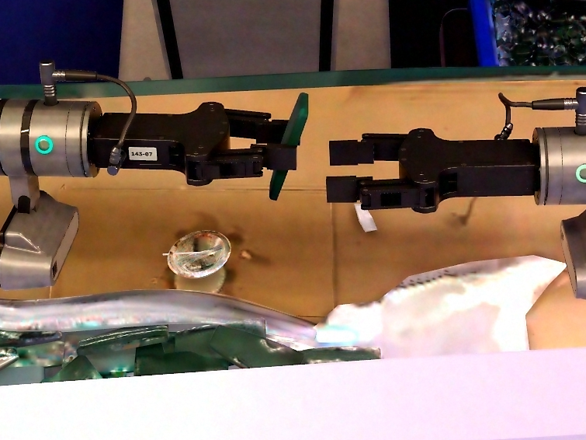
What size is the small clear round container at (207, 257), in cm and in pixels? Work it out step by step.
Physical size: about 5.7 cm
Edges: (170, 269), (228, 239)
Apparent size = sqrt((228 - 170)^2 + (269 - 239)^2) = 65 px
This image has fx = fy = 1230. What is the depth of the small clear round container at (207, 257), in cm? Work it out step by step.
Depth = focal length * physical size / apparent size = 1230 * 5.7 / 65 = 107.9 cm
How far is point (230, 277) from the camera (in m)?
1.11
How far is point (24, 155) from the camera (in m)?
0.89
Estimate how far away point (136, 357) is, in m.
1.06
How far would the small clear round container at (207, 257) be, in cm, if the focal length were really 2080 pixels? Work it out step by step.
Depth = focal length * physical size / apparent size = 2080 * 5.7 / 65 = 182.4 cm
